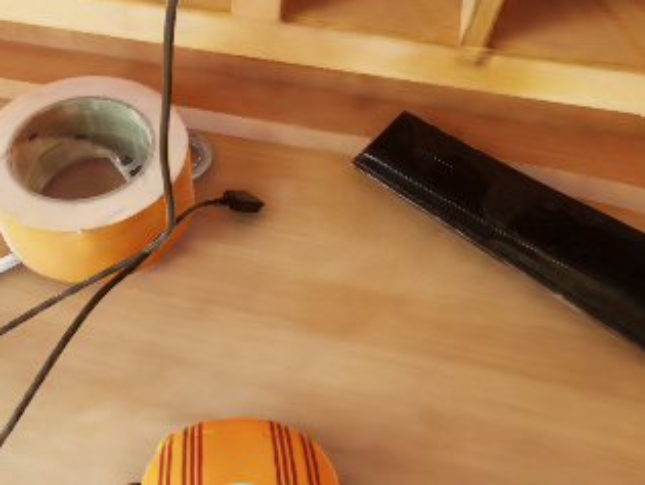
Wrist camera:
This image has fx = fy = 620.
Measured from the camera, the spot at (x=574, y=299) is 0.349 m away.
Of the spot at (x=232, y=432) and the spot at (x=557, y=291), the shallower in depth is the spot at (x=232, y=432).
Comparing the spot at (x=91, y=213) with the spot at (x=539, y=242), the nearer to the camera is the spot at (x=91, y=213).
From where the picture was taken, the spot at (x=11, y=162) is about 0.309 m away.
Along the camera's viewing axis, the spot at (x=37, y=271) is 0.324 m out.
